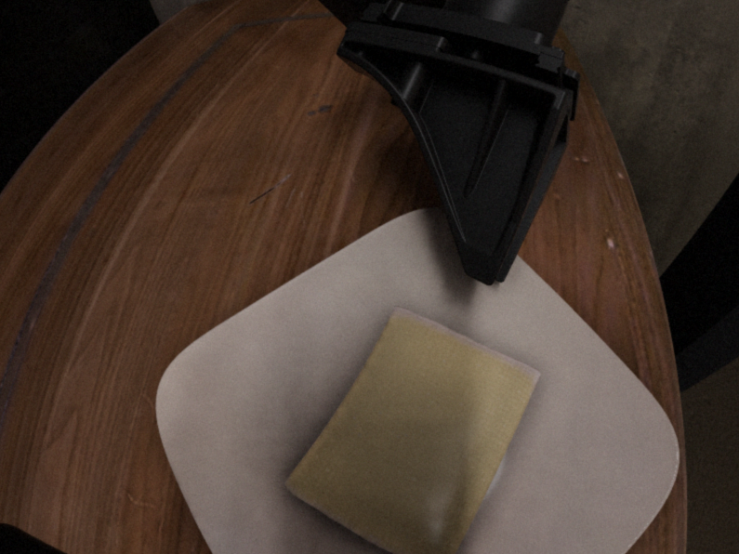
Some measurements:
Q1. How much more distant from the viewpoint is the spot at pixel [618, 206] than the pale yellow sponge at [413, 450] in mm? Leave out the unit.
A1. 89

Q2. How far is the spot at pixel [126, 466] from me, looking through this camera in mm? Leave out the unit.
A2. 180

Q3. Is the spot at pixel [144, 9] nearer to the point the photo was taken from than the spot at pixel [166, 137]? True or false?
A3. false

Q4. What's the as-the-crow-flies distance from the pale yellow sponge at [413, 450] to the spot at pixel [641, 8] in mm? Leave out the unit.
A4. 850

Q5. How far from the camera would you say the spot at pixel [702, 357] is in mm? Leave out the unit.
A5. 446

